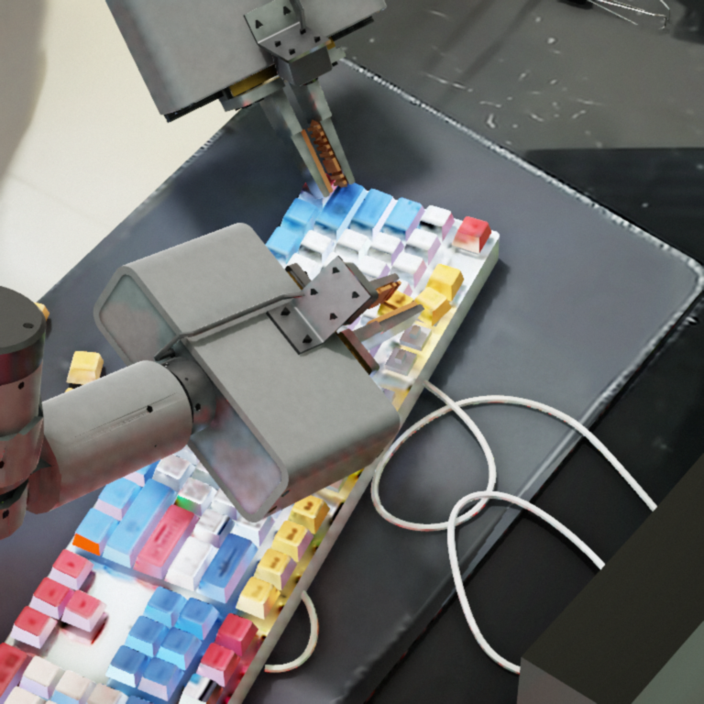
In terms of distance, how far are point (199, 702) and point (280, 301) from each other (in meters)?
0.201

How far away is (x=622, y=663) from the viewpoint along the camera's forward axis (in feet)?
1.612

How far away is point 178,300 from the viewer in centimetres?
109.6

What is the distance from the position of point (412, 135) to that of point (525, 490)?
0.254 m

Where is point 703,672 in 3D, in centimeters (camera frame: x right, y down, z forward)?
(8.2, 7.4, 52.7)

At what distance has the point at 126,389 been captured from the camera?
1.048 meters

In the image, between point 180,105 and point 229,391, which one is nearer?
point 229,391

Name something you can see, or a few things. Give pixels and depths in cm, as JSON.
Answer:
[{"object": "yellow keycap", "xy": [434, 313], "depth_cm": 122.5}, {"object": "white keyboard cable", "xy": [456, 408], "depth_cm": 122.1}, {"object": "red keycap", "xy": [474, 235], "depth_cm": 125.3}]

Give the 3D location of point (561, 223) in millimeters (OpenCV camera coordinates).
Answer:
(120, -74, 1303)

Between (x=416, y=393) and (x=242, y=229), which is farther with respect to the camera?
(x=416, y=393)

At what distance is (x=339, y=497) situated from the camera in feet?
3.849

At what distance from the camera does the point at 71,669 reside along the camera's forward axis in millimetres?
1125

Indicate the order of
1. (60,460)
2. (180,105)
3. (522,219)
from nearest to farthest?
(60,460)
(180,105)
(522,219)

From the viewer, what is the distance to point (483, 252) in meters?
1.265

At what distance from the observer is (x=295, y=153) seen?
1.266m

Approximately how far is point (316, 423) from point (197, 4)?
266 millimetres

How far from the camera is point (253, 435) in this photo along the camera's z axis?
3.520 feet

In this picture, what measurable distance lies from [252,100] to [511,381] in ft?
0.683
